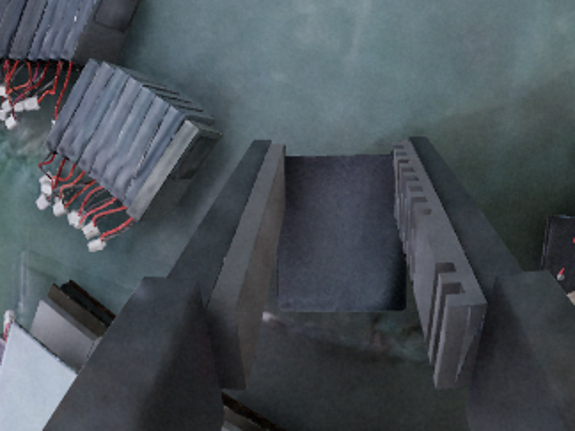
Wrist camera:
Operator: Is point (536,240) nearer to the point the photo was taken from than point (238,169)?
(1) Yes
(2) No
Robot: 2
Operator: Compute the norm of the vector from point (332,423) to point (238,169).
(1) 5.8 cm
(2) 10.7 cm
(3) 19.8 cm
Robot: 2
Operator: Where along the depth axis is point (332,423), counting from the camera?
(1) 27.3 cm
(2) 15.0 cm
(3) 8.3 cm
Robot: 2
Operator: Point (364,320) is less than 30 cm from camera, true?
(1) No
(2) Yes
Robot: 2
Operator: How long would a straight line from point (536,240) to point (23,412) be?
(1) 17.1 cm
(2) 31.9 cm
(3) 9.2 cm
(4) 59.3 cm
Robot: 1
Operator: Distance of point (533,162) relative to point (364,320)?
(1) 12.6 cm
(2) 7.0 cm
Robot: 2
